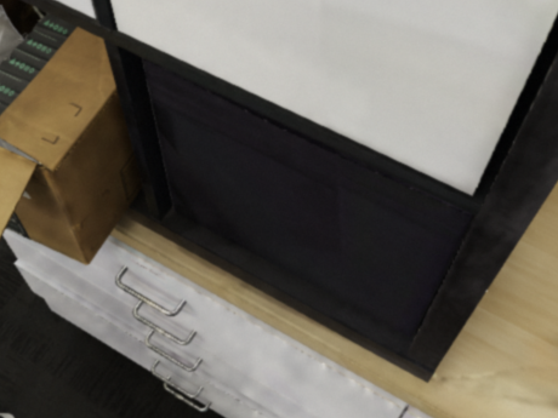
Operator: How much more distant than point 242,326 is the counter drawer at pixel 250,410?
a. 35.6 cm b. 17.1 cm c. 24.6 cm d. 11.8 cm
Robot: a. 35.6 cm
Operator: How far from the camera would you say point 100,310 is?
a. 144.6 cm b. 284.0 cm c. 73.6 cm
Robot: a. 144.6 cm
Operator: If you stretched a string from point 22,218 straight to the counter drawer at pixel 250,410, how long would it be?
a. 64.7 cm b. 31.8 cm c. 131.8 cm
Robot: a. 64.7 cm
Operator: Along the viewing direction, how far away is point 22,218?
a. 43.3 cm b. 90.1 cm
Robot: b. 90.1 cm
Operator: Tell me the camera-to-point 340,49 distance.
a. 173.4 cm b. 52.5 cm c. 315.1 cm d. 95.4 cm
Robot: b. 52.5 cm
